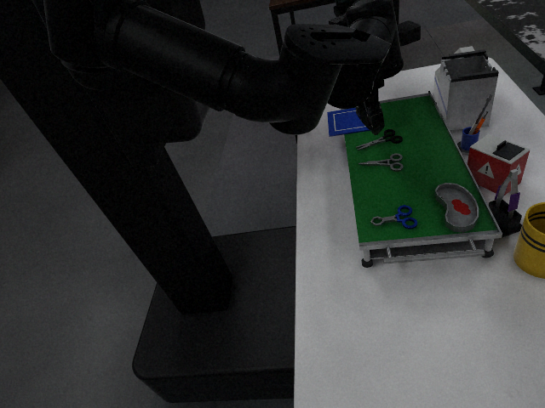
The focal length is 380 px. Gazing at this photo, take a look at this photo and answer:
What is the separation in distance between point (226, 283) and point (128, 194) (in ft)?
1.716

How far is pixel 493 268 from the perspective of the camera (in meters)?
0.692

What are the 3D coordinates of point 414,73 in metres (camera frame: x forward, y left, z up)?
(1.275, -0.475, 0.438)

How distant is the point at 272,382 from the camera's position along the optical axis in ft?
3.844

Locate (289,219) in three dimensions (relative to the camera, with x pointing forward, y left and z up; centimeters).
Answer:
(203.2, -9.4, -8.4)

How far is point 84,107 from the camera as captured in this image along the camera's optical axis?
77.1 centimetres

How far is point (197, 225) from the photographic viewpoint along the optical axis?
1142 millimetres

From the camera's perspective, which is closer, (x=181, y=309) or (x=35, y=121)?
(x=35, y=121)

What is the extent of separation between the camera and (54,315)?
73.89 inches

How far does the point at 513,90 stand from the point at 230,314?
43.25 inches

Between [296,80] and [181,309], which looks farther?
[181,309]

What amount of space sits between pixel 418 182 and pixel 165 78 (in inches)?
21.93

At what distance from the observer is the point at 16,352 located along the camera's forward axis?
1760 millimetres

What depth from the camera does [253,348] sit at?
117.7 cm

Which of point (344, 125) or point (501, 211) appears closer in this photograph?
point (501, 211)

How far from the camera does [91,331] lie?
5.766 ft

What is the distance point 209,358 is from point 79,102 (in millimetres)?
832
